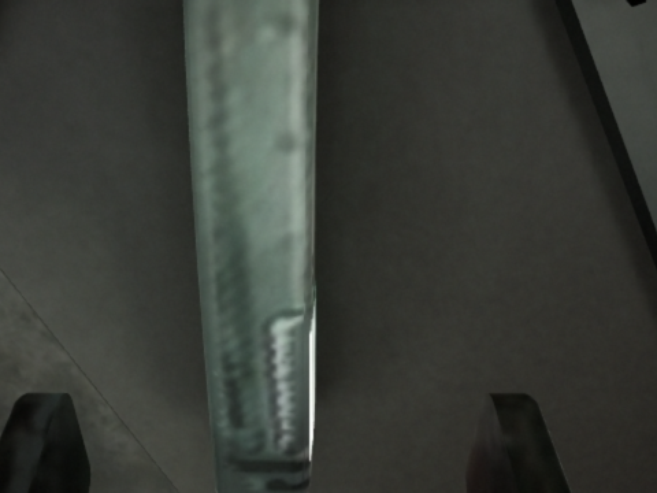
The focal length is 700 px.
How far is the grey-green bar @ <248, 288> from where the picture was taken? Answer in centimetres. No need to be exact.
14 cm
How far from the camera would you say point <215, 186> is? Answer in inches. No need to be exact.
5 in
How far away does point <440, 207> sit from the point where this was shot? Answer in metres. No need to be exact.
0.18 m
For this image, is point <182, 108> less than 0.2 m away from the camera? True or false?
True
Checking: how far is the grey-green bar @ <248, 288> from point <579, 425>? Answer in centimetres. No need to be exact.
12 cm
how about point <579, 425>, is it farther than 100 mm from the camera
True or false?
True
